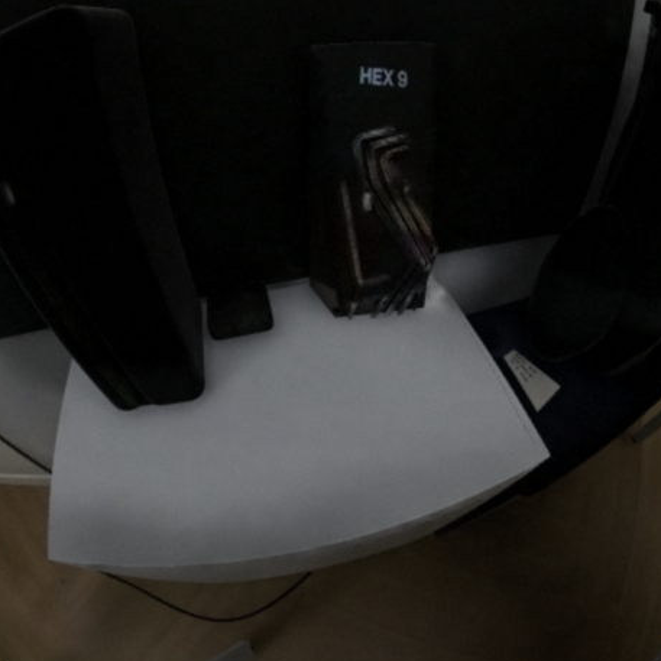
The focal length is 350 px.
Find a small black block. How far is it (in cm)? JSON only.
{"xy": [245, 300], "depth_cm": 33.2}
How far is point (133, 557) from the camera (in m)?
0.171
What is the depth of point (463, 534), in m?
0.596
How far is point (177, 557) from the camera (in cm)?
17.7
